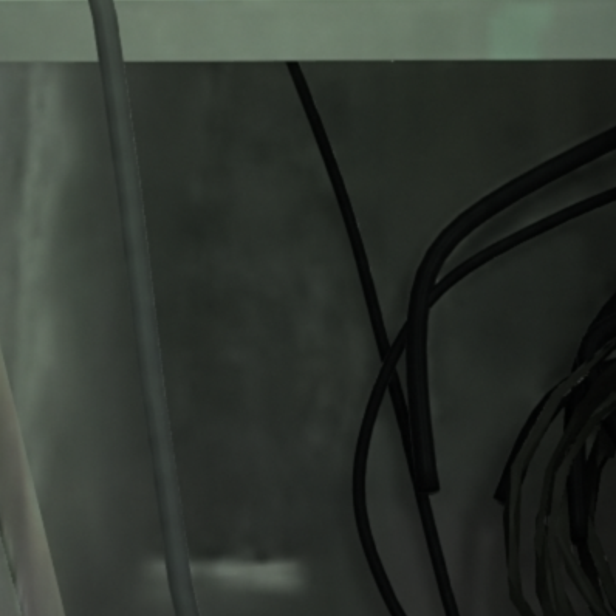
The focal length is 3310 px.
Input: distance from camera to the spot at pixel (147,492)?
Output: 1.43 m
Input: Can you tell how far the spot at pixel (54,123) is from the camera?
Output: 1.52 m
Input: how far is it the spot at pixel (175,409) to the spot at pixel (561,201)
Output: 0.20 m
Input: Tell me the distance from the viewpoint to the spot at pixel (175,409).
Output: 1.45 m
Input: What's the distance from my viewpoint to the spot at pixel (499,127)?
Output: 1.51 m
